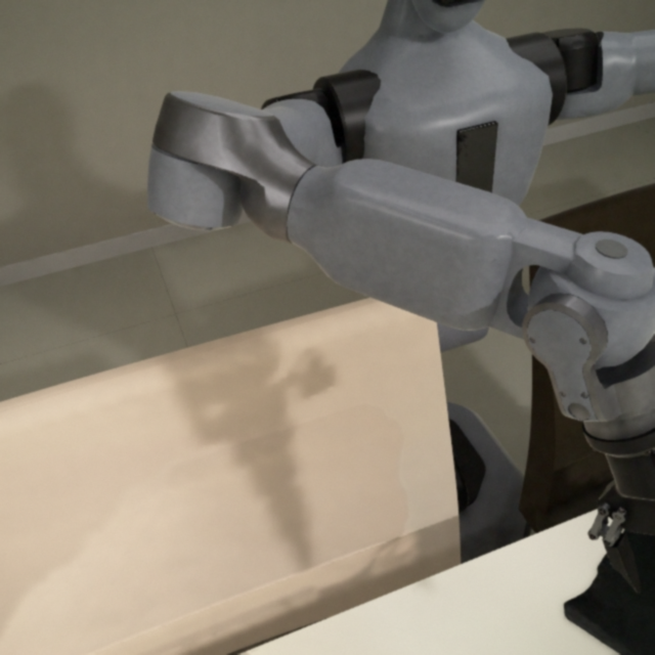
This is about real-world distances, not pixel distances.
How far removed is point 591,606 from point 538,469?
1.481ft

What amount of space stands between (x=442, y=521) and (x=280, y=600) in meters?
0.287

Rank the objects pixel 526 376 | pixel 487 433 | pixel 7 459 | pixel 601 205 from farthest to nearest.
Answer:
1. pixel 526 376
2. pixel 487 433
3. pixel 601 205
4. pixel 7 459

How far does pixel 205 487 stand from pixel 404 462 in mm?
304

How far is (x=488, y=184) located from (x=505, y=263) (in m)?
0.500

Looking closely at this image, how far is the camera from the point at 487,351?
7.663 ft

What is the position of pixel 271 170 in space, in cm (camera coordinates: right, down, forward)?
(-4.6, -13.0, 58.7)

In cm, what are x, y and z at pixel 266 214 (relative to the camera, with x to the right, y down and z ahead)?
(-5.1, -9.4, 59.4)

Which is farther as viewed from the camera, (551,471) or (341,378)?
(551,471)

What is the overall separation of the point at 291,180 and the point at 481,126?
0.441 meters

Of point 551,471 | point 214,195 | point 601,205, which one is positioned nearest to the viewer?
point 214,195

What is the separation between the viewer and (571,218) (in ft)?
3.706

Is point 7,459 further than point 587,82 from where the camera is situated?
No

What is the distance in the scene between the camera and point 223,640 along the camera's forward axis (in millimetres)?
1127

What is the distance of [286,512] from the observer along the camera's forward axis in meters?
1.052

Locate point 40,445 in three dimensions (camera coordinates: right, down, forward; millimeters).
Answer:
(-361, 149, 894)

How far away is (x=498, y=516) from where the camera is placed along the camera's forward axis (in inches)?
60.51

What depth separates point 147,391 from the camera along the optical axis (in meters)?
0.917

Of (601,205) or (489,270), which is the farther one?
(601,205)

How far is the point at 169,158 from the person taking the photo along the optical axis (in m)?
0.609

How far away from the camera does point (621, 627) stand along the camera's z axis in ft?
2.724

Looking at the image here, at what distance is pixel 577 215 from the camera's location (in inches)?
44.66

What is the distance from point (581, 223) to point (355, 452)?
511 millimetres
